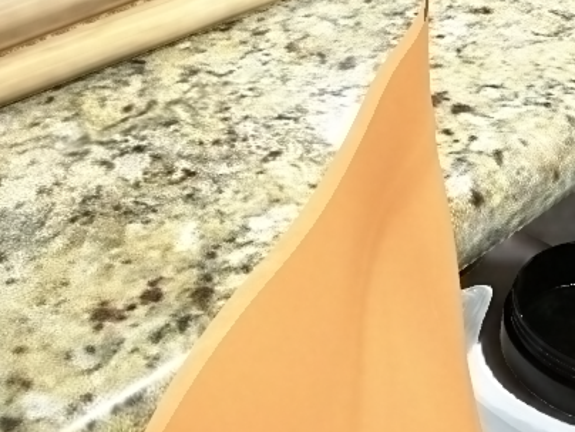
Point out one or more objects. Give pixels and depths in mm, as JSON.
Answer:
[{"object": "orange sheet", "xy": [310, 405], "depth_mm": 109}]

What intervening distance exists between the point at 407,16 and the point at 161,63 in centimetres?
11.5

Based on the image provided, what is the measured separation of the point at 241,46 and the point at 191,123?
68 millimetres

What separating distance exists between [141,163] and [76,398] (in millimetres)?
113

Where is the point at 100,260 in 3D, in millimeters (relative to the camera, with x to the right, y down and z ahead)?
(-56, 13, 304)

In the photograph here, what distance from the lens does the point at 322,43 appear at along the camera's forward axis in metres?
0.43

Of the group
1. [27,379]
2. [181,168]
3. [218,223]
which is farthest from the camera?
[181,168]

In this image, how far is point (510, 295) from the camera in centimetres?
45.1

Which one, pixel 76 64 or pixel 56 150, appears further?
pixel 76 64

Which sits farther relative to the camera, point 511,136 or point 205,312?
point 511,136

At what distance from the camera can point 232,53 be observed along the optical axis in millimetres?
421

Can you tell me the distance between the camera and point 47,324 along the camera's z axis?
0.28 m

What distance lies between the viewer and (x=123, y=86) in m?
0.40

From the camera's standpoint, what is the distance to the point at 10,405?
255 millimetres

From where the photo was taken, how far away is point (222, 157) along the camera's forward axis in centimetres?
35.1

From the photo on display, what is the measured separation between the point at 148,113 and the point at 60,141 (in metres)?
0.04

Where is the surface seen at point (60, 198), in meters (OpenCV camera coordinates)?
(-0.074, -0.006, 0.332)

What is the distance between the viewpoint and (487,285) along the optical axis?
484 millimetres
